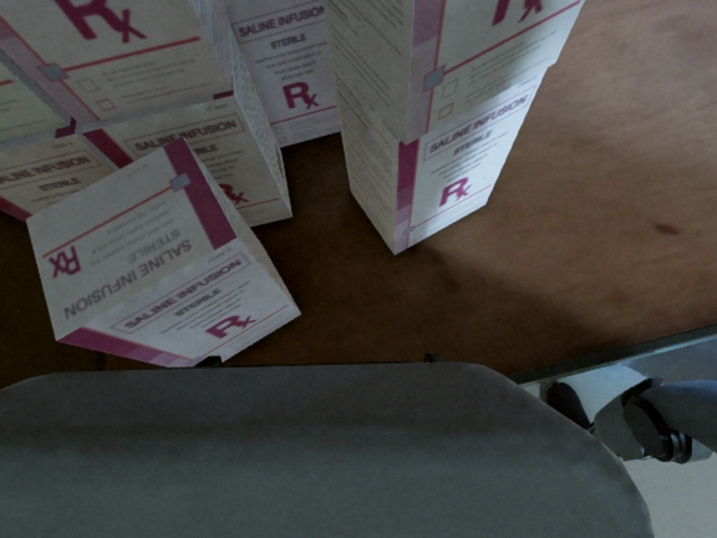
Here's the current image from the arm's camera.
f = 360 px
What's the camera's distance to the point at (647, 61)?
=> I'd say 11.8 inches.
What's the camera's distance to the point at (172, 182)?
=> I'd say 5.9 inches.
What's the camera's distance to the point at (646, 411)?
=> I'd say 20.9 inches.
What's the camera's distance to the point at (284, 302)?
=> I'd say 8.3 inches.
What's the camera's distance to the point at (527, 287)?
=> I'd say 9.3 inches.
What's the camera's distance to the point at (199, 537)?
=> I'd say 0.7 inches.
